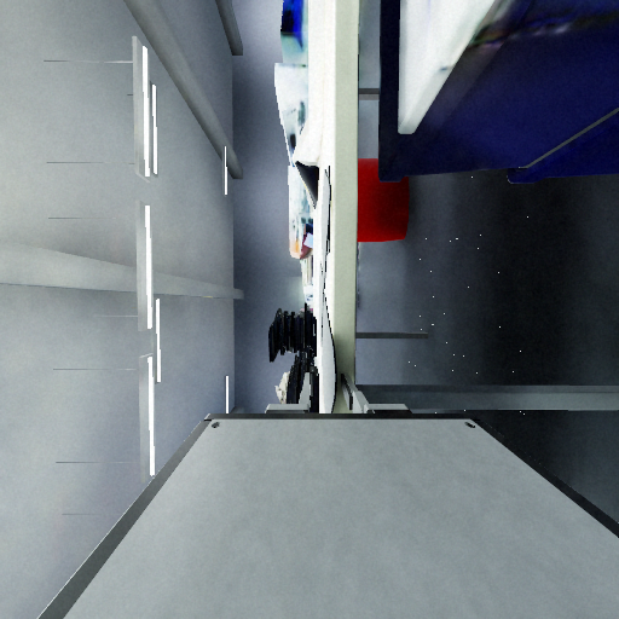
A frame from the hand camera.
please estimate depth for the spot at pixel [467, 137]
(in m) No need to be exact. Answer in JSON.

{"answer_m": 0.29}

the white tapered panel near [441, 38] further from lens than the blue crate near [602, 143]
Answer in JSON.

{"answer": false}

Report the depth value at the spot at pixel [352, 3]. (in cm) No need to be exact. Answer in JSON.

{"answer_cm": 21}

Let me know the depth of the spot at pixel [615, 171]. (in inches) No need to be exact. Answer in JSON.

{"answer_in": 14}

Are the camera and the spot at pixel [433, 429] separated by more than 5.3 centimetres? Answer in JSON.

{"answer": true}

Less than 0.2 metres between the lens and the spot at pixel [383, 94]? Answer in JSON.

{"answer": false}

